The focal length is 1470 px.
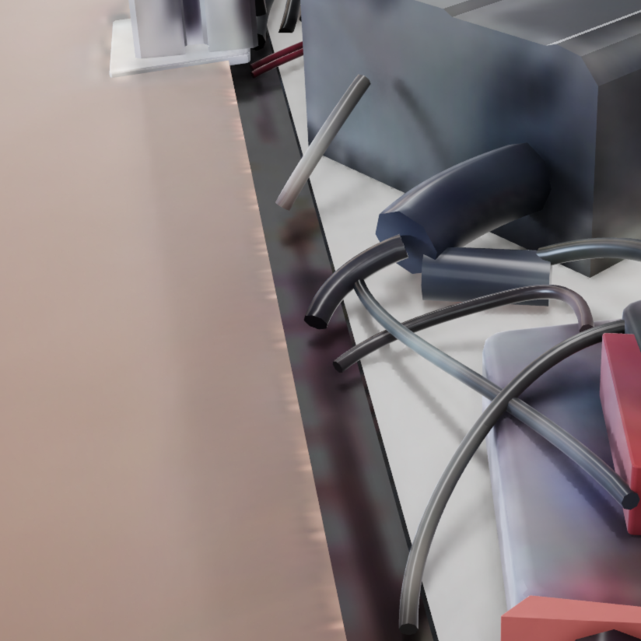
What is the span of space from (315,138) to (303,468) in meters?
0.151

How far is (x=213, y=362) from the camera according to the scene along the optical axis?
0.324 meters

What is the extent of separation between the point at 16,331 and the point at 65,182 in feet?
0.303

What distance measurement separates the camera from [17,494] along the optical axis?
0.282 meters

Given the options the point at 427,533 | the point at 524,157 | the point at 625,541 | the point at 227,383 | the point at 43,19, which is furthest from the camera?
the point at 43,19

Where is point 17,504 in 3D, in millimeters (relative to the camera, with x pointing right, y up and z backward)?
(-58, -35, -279)

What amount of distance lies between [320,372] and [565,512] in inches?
4.27

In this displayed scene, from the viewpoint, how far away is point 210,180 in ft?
1.377

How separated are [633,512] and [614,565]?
0.033 feet

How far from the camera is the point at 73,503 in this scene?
27.8 cm

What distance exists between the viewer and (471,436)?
0.280m

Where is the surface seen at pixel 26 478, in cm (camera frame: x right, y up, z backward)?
(-5.7, -3.1, -28.7)

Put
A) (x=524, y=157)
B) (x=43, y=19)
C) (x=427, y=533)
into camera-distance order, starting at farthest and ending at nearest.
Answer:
(x=43, y=19) → (x=524, y=157) → (x=427, y=533)

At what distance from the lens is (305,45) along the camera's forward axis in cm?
45.5

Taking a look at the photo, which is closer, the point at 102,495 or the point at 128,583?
the point at 128,583

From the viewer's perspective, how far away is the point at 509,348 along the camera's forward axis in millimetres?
308

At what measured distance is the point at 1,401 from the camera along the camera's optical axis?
0.314 metres

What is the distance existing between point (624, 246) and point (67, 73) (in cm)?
24.9

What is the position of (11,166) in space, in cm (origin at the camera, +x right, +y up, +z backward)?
(-9.2, 4.6, -43.8)

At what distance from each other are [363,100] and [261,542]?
205mm

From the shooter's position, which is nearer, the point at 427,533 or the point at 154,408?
the point at 427,533

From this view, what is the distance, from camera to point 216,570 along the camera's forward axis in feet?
0.845
